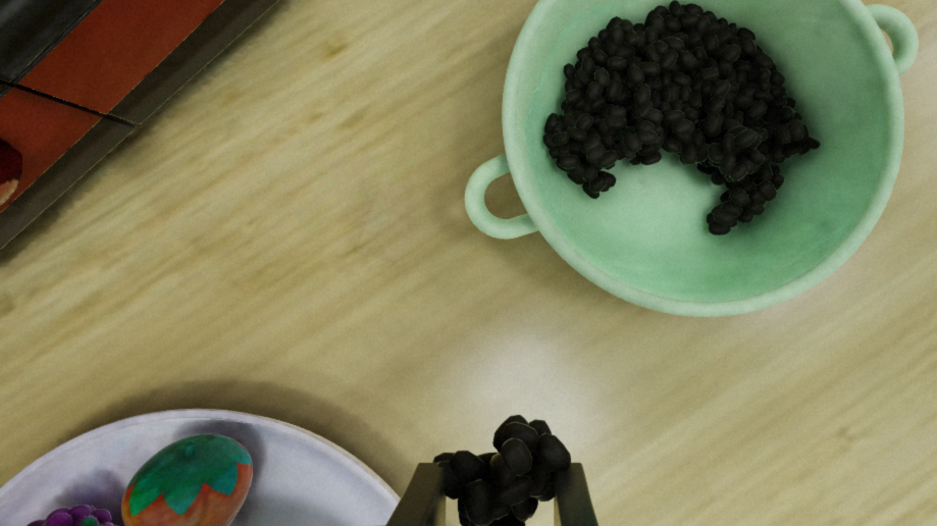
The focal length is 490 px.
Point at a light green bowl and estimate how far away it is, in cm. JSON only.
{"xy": [826, 37], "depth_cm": 21.2}
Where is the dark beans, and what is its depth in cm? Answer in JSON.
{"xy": [681, 109], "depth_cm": 23.2}
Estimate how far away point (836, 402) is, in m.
0.234
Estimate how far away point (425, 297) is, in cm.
24.0
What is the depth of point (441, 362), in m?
0.238
